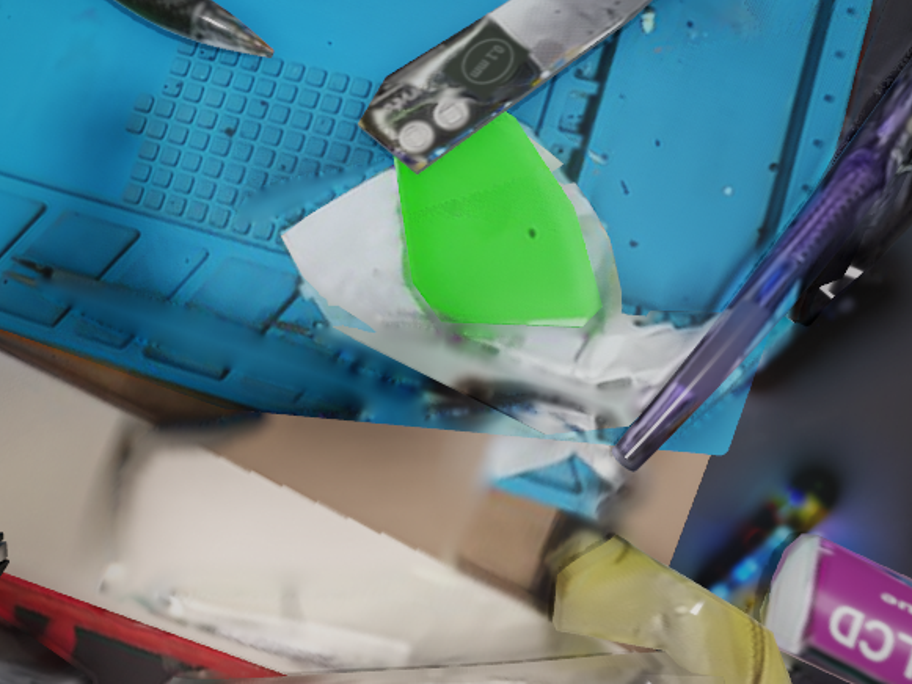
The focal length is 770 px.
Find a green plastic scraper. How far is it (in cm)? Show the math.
Pixel: (488, 239)
Edge pixels: (464, 141), (516, 324)
Size in the image = √((516 − 464)² + (324 − 141)²) = 190 px
Real size ≈ 6.1 cm
Depth = focal length × real size / size in the image = 770 × 6.1 / 190 = 24.7 cm
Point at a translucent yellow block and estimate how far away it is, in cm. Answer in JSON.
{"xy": [608, 609], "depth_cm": 20.5}
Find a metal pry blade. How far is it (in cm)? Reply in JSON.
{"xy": [539, 36], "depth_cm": 24.9}
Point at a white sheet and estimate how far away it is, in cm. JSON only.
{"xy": [360, 231], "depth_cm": 24.7}
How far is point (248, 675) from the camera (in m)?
0.228
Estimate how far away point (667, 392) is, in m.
0.225
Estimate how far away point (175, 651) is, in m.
0.232
